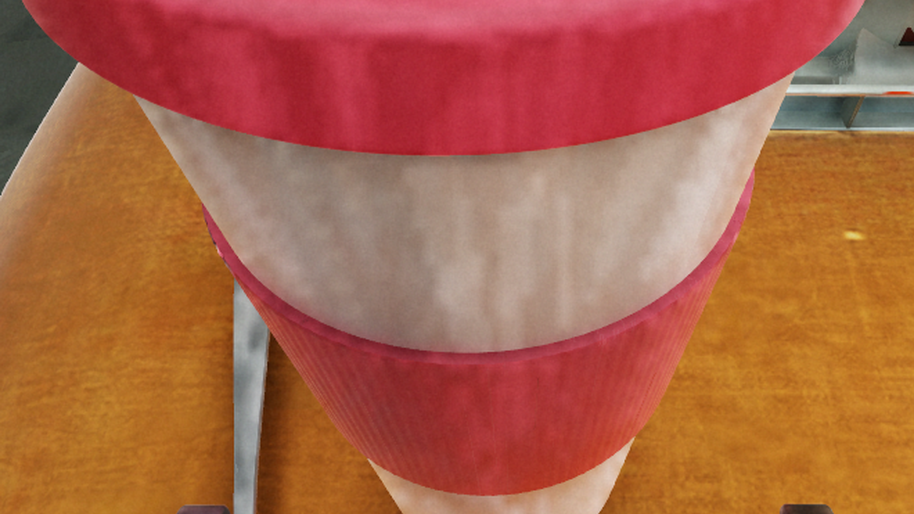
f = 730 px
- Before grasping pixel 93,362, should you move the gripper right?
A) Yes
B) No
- B)
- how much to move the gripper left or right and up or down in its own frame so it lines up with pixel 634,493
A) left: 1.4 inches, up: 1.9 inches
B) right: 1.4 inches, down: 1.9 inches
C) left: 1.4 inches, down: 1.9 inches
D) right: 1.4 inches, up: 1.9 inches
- B)
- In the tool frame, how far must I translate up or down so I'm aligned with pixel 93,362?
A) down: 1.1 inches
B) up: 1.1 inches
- A)
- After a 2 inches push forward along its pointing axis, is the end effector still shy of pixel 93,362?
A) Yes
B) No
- A)
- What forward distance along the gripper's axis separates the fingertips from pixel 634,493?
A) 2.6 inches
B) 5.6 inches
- A)
